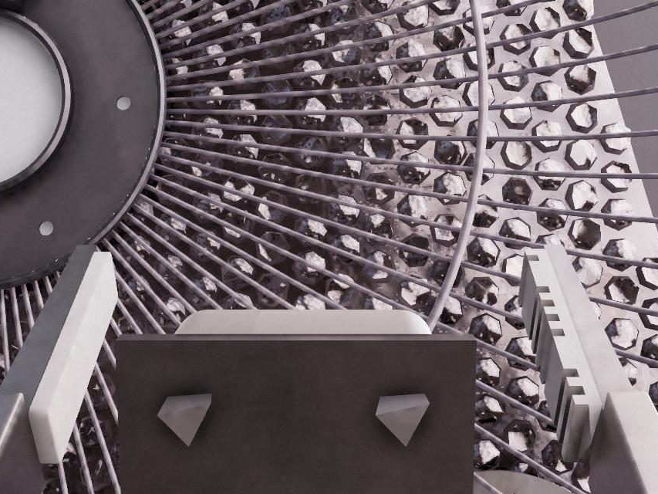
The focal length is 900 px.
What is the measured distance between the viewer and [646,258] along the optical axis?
0.897ft

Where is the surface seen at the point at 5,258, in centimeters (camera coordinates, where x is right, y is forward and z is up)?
(-9.6, 26.7, -0.4)

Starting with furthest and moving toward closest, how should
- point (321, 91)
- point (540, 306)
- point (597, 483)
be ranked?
point (321, 91), point (540, 306), point (597, 483)

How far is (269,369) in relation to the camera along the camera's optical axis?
67 mm

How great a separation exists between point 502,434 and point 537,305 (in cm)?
11.9

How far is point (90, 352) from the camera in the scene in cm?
15.4

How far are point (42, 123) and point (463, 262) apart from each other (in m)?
0.133

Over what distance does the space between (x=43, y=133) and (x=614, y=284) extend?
179 millimetres

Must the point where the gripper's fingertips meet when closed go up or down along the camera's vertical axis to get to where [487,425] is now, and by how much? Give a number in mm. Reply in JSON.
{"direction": "down", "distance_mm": 48}

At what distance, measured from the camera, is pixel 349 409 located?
0.068 metres

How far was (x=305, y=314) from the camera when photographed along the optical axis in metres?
0.082

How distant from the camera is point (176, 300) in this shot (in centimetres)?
26.8

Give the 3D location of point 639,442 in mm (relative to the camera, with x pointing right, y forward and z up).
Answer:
(42, 120, -26)

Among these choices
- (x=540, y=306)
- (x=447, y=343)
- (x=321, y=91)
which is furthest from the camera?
(x=321, y=91)

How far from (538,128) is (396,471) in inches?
8.77

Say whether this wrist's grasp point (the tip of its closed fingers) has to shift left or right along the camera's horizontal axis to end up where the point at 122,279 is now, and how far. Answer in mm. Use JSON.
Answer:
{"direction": "left", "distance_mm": 59}

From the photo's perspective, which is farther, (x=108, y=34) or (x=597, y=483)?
(x=108, y=34)

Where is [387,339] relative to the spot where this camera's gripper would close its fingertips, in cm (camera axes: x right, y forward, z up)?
(0.6, -10.4, -0.2)

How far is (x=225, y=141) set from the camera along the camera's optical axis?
26.9cm

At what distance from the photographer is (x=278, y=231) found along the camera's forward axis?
0.272 m

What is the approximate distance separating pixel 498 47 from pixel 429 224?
0.067 meters

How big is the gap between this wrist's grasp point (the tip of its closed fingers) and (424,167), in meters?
0.096

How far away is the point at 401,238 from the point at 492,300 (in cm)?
3.3

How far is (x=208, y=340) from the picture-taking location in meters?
0.067

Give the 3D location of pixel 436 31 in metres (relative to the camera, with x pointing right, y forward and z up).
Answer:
(0.033, 0.279, 0.067)

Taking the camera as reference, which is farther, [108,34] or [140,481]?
[108,34]
